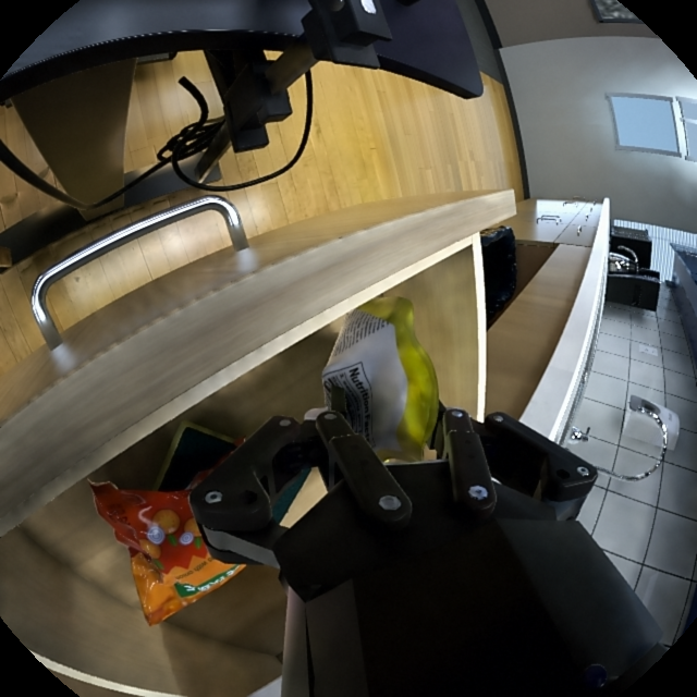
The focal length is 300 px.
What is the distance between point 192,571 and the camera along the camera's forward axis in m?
0.127

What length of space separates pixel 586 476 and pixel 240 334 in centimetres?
11.9

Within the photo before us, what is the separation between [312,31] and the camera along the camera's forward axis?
6.5 centimetres

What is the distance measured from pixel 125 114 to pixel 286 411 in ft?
1.049

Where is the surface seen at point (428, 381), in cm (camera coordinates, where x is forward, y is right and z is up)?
(11.7, 3.2, -1.3)

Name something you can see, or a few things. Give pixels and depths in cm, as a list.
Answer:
- dark green sponge (198, 451): 15.9 cm
- faucet spout (661, 425): 50.1 cm

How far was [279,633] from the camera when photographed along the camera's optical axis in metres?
0.278

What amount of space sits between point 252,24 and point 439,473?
187 millimetres

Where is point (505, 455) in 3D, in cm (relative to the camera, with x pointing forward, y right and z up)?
(12.0, 7.2, -4.9)

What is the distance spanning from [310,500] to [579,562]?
26.1cm

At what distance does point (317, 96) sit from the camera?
0.836m

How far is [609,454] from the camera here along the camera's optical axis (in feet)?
2.356

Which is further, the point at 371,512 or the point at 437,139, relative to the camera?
the point at 437,139

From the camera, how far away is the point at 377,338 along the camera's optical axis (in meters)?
0.147

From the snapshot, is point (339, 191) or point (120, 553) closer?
point (120, 553)

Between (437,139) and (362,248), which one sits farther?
(437,139)

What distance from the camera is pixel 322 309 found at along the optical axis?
0.087 meters

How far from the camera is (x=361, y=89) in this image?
939 mm
